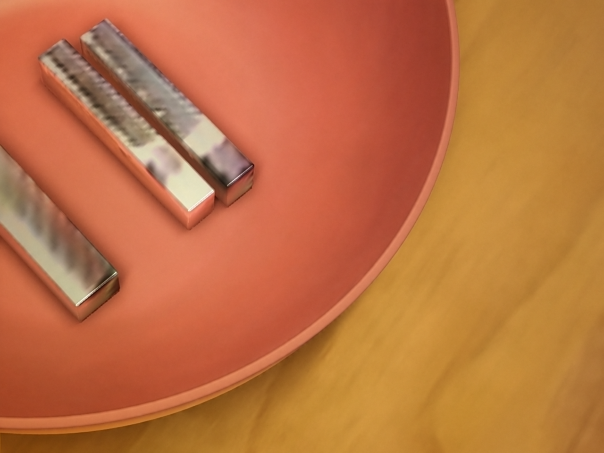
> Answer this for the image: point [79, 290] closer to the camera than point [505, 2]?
Yes
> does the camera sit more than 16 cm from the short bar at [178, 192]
Yes
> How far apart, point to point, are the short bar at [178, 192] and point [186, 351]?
3.9 cm
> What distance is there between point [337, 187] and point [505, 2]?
8.8 cm
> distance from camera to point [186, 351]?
27.4 cm
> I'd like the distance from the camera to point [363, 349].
29.2 cm
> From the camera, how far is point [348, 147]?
29.1 cm
